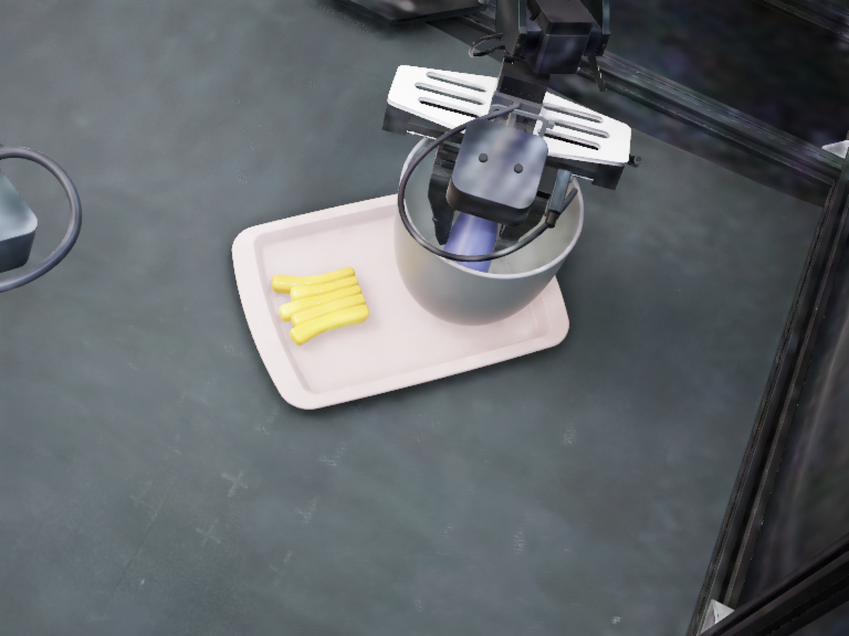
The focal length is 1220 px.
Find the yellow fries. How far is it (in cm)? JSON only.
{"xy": [325, 294], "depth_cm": 85.3}
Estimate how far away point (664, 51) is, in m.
1.039
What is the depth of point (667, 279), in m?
0.925
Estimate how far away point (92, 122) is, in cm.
90.5
